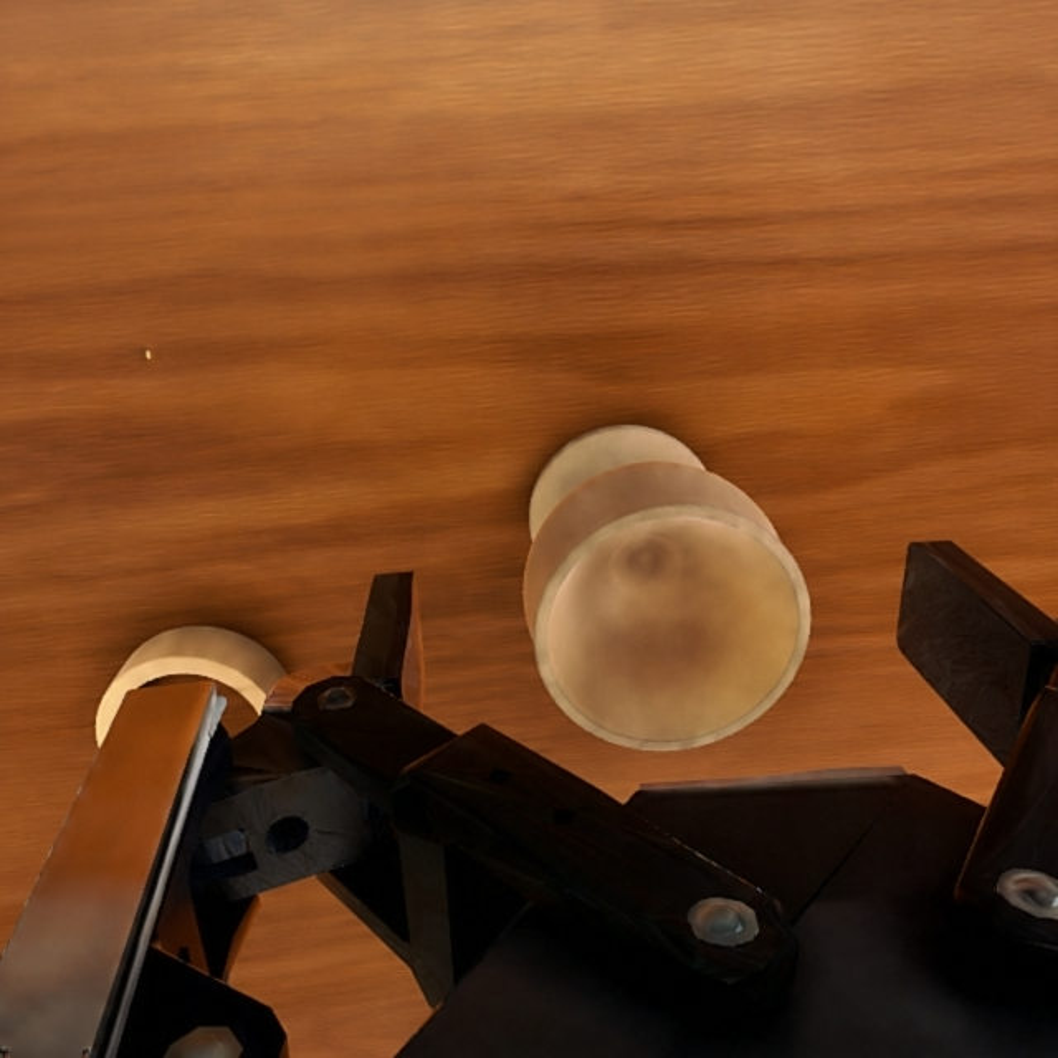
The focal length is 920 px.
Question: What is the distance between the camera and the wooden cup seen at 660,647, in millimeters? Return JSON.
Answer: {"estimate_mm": 176}

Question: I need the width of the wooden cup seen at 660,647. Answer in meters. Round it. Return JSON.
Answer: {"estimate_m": 0.04}

